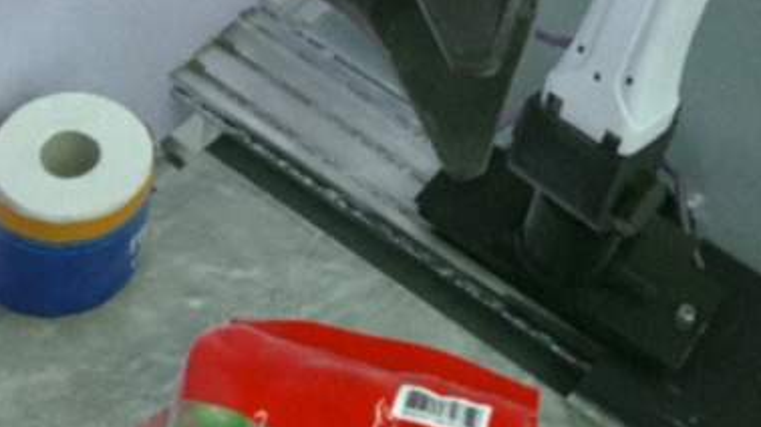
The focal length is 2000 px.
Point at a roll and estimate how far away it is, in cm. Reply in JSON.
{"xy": [85, 168], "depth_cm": 122.0}
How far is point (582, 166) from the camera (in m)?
1.133
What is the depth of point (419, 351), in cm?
75.5
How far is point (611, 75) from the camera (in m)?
1.103
